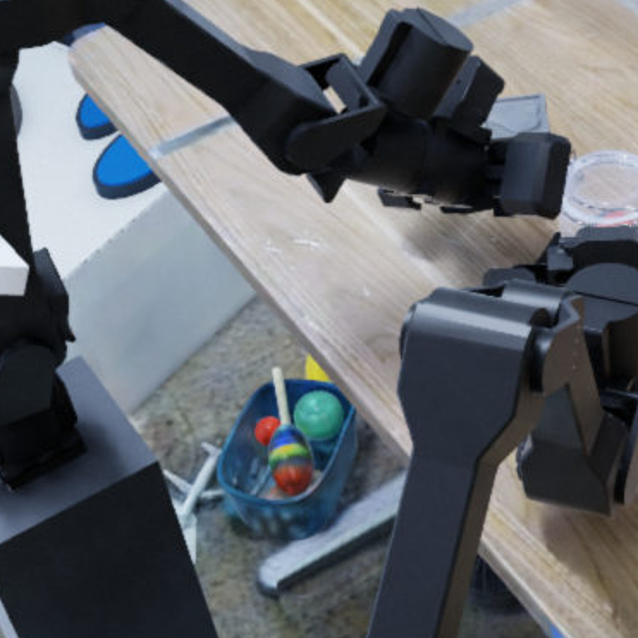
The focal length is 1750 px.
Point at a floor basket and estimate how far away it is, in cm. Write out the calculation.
Pixel: (306, 470)
Opposite edges: (252, 529), (326, 382)
Size in pixels = √((326 - 252)² + (529 - 382)²) = 165 px
Physical size ≈ 22.3 cm
Depth = focal length × physical size / size in pixels = 1750 × 22.3 / 165 = 236.5 cm
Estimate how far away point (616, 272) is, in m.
1.171
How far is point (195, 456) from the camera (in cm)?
244.4
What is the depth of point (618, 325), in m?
1.141
